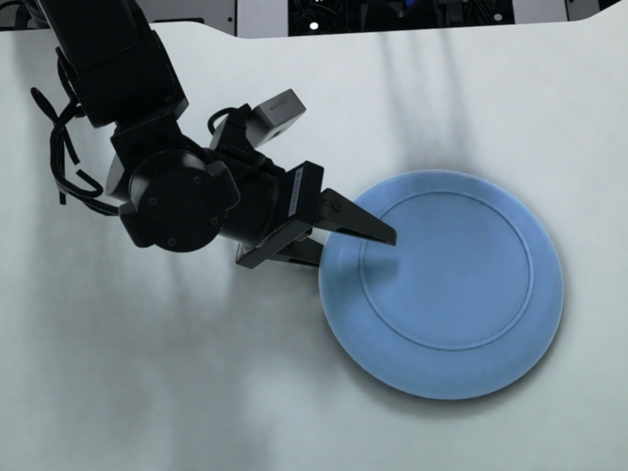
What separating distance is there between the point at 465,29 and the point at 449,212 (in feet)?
0.704

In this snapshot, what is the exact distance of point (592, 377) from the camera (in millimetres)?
777

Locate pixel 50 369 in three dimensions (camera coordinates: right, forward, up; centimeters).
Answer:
(-20.9, 81.1, -10.7)

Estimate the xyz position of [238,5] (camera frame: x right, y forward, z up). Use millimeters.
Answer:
(-80, 1072, 243)

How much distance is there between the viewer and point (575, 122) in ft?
2.881

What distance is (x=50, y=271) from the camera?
0.849 metres

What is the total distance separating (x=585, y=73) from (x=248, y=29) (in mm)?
355

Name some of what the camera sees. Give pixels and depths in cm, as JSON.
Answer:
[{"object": "blue plate", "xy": [422, 304], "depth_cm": 77.0}]

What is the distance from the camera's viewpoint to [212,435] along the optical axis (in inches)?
30.62

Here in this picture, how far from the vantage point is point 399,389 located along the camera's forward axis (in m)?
0.767

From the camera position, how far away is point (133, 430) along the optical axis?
784mm

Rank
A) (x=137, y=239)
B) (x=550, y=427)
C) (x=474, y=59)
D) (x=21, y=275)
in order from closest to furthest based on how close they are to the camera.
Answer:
(x=137, y=239) < (x=550, y=427) < (x=21, y=275) < (x=474, y=59)

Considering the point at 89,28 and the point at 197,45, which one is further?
the point at 197,45

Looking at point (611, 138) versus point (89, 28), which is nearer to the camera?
point (89, 28)

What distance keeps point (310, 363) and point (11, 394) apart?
0.778ft

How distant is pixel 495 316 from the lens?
0.768 metres

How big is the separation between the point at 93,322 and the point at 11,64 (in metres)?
0.279

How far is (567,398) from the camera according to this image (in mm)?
771
